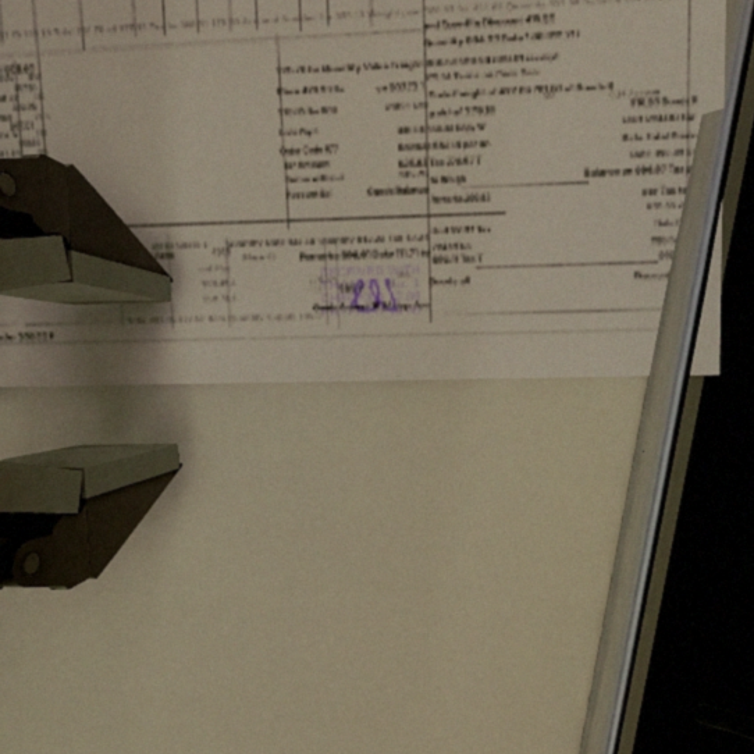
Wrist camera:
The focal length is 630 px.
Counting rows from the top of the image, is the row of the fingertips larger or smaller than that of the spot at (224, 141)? larger
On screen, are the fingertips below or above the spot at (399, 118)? below
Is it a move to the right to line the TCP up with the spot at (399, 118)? yes
